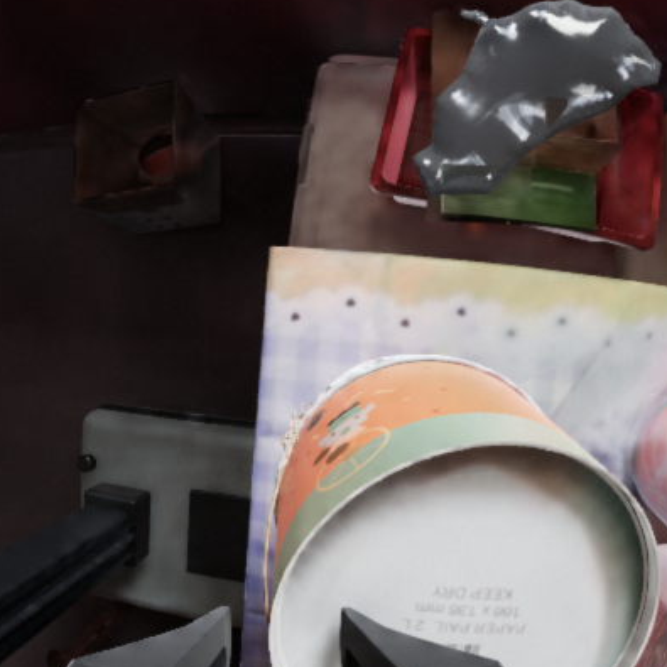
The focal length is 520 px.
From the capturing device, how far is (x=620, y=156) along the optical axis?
2.643 ft

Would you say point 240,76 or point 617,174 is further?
point 240,76

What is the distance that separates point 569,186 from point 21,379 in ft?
4.654

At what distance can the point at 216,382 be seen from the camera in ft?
4.100

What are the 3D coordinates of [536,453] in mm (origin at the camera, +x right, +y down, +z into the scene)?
(61, 35, 143)

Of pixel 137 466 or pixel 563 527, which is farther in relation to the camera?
pixel 137 466

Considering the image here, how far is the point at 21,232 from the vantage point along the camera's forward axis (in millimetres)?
1303

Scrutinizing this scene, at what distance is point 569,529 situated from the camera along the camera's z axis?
142mm

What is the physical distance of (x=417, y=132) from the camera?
0.876 meters

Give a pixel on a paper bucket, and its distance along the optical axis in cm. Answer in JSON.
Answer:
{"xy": [482, 520], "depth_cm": 14.4}

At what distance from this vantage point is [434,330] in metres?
0.505

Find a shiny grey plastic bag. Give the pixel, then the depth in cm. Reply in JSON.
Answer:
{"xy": [487, 134], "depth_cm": 63.7}

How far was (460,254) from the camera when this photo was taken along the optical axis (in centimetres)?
86.7

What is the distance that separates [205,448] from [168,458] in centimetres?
8.9

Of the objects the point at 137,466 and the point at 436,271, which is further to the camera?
the point at 137,466

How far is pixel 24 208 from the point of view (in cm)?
130.6

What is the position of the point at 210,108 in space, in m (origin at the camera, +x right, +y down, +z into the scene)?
(-0.296, -0.561, 1.174)

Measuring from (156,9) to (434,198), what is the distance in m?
0.588

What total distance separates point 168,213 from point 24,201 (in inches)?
22.49
